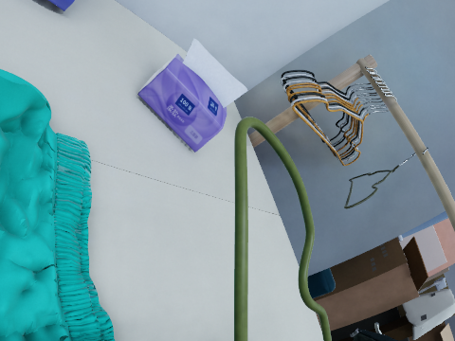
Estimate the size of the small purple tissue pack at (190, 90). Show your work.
Real size ≈ 12.0 cm
Edges: (164, 64), (224, 124)
Size in pixels = √((224 - 164)² + (124 - 64)²) = 85 px
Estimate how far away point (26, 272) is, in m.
0.137
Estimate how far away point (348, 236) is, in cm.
100.8
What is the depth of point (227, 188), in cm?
44.9
